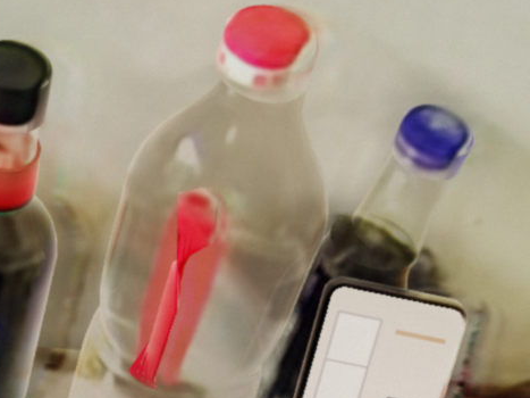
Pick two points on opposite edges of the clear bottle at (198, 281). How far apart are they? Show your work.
True size ≈ 9.2 cm
Endpoints: (105, 257), (293, 307)
Apparent size = √((293 − 105)² + (307 − 257)²) = 195 px
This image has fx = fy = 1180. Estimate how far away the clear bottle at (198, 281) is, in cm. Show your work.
Distance = focal length × true size ÷ apparent size = 1180 × 9.2 ÷ 195 = 55.7 cm
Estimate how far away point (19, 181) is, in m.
0.504
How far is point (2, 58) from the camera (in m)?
0.475
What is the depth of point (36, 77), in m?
0.471
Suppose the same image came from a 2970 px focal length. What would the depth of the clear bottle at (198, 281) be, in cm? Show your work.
Distance = focal length × true size ÷ apparent size = 2970 × 9.2 ÷ 195 = 140.1 cm
